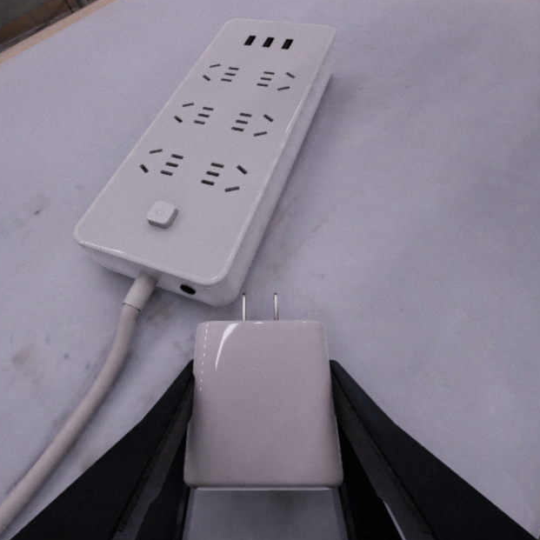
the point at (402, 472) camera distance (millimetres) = 58
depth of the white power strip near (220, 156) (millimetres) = 156
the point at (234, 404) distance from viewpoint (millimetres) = 85
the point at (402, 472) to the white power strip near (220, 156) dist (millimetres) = 152
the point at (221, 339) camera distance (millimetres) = 95
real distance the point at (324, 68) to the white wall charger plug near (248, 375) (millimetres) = 207
